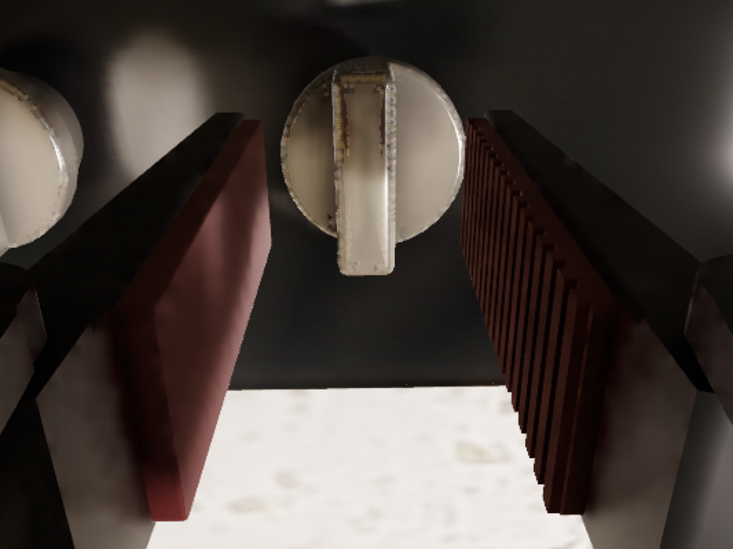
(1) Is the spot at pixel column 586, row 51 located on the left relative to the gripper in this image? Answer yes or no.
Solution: no
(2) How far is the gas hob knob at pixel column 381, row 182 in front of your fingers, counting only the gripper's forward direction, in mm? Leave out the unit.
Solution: 26
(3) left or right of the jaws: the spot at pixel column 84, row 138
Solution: left
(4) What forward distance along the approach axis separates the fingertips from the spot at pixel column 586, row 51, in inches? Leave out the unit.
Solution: 2.8
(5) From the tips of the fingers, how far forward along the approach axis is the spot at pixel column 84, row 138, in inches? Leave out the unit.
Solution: 2.8
